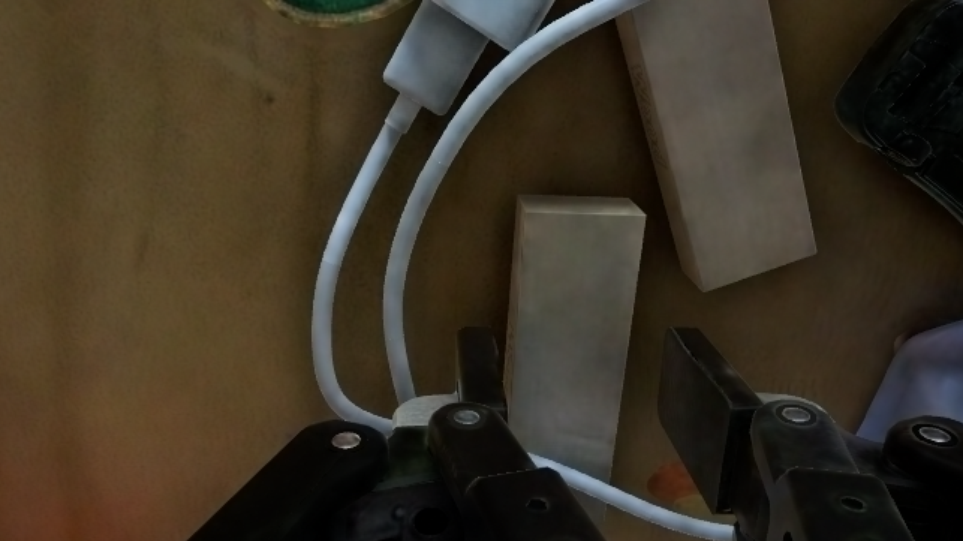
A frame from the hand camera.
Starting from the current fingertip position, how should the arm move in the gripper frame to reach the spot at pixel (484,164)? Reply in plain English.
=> The three-part move needed to put the fingertips on the spot at pixel (484,164) is 19 mm to the left, 40 mm up and 15 mm forward.
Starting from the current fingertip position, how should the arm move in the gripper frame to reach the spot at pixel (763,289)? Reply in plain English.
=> The three-part move needed to put the fingertips on the spot at pixel (763,289) is 45 mm to the right, 11 mm up and 15 mm forward.
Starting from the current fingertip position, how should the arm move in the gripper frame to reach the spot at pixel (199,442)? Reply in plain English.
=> The three-part move needed to put the fingertips on the spot at pixel (199,442) is 86 mm to the left, 26 mm down and 15 mm forward.
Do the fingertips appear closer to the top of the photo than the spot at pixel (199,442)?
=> Yes.
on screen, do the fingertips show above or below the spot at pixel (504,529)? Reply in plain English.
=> In the picture, the fingertips are above the spot at pixel (504,529).
